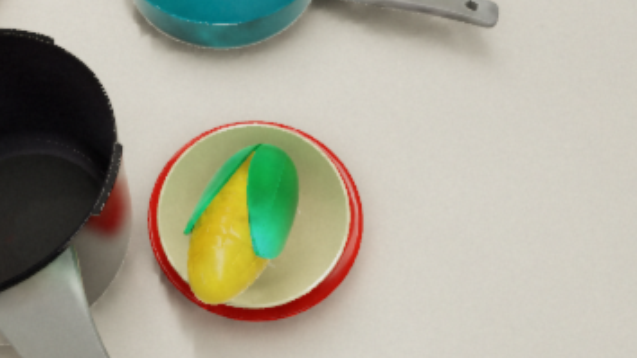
teleop here, will the toy corn cob fit between the pads at 2 centimeters open? Write 1 for yes and 0 for no.
Answer: 0
